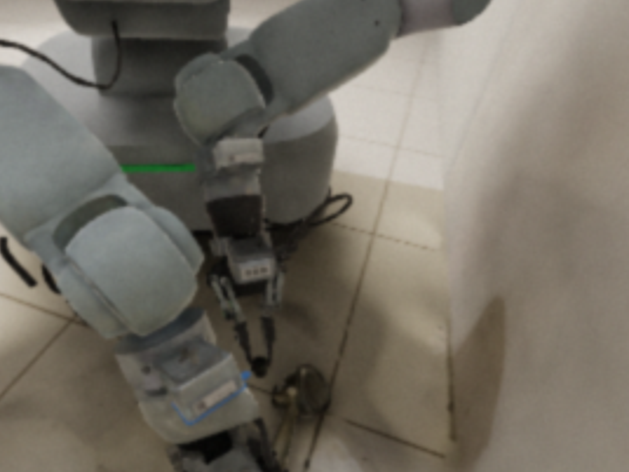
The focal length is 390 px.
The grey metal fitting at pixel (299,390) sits 49 cm from the camera.
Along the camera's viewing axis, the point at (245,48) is 44 cm out.
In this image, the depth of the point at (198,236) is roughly 63 cm.
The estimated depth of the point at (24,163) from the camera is 27 cm.
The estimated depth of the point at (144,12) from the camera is 45 cm.
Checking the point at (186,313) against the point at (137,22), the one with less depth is the point at (186,313).
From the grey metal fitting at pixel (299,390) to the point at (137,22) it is 49 cm.
